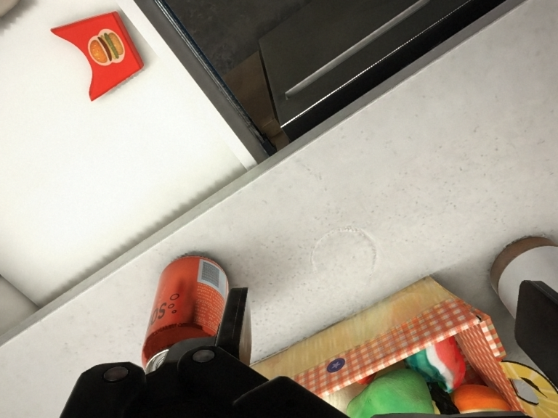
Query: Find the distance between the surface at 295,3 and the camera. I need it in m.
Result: 1.161 m.
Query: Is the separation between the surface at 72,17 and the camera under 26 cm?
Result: Nope.
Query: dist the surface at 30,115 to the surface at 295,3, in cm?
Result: 80.4 cm.
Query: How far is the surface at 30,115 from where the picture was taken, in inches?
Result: 21.2 in.
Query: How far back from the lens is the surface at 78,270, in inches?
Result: 24.8 in.
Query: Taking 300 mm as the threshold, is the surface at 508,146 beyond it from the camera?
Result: Yep.
